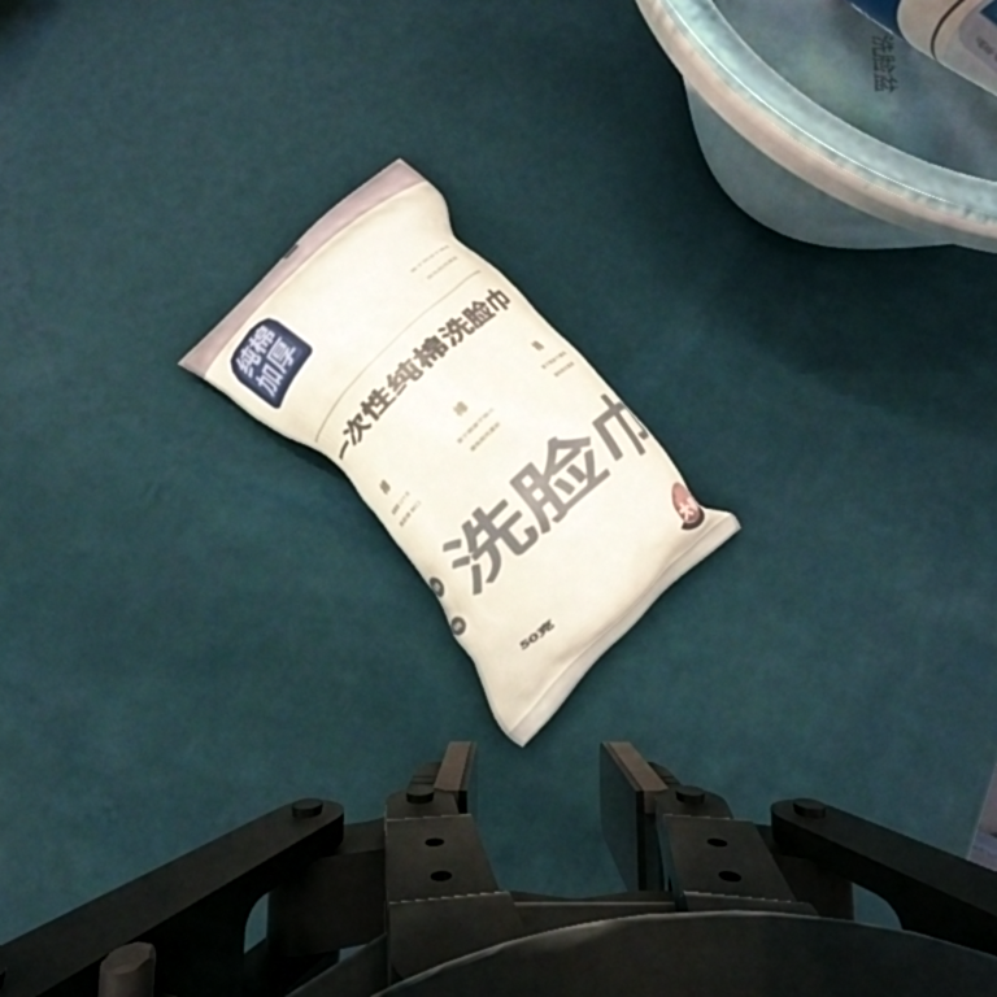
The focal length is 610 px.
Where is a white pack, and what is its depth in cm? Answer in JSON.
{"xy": [615, 523], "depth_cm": 19.7}
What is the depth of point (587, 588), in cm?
19.5
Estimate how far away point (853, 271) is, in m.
0.251
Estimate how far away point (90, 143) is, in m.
0.261
